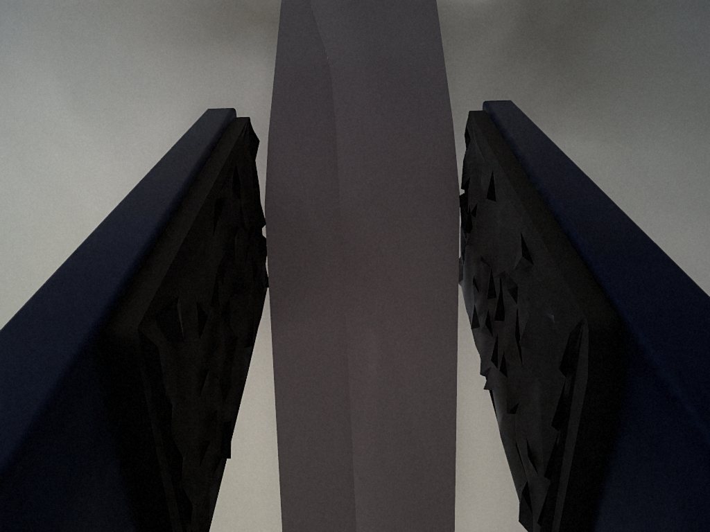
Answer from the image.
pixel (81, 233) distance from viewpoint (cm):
14
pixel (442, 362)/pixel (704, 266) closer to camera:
pixel (442, 362)
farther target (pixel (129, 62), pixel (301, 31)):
pixel (129, 62)
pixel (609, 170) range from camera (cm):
13
